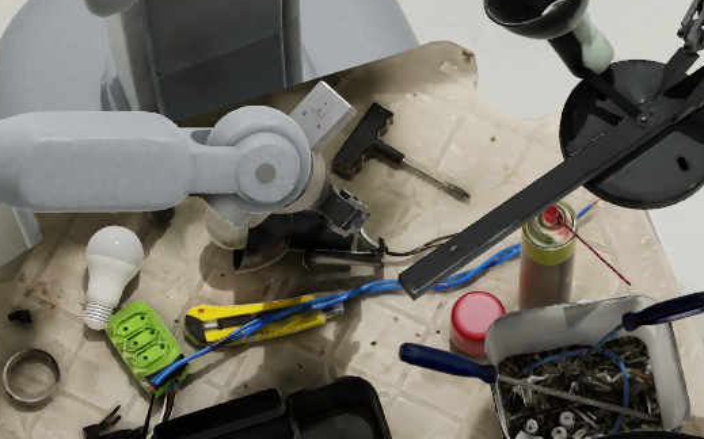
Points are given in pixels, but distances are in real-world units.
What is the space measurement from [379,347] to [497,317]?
127 mm

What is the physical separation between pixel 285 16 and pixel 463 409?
0.577 m

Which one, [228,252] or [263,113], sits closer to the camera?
[263,113]

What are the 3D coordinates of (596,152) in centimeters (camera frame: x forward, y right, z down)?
(225.0, 21.2, -5.8)

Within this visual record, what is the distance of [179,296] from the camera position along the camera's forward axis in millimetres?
2648

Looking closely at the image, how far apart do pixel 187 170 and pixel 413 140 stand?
0.516 m

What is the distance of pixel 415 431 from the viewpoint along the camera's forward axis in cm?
258.0

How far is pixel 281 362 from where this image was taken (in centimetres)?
261.5

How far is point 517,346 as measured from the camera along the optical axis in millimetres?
2557

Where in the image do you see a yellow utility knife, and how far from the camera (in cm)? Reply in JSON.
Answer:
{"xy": [219, 324], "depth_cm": 261.9}

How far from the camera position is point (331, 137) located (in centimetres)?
235.8

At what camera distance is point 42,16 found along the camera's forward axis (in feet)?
10.959

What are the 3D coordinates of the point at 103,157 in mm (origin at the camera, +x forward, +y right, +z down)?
(2215, -213, -53)

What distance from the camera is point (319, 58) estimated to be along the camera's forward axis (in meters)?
3.287

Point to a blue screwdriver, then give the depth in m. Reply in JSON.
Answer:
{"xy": [451, 359], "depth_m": 2.446}

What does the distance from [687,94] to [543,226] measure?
8.72 inches

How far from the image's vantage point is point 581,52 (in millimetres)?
2253

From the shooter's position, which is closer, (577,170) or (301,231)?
(577,170)
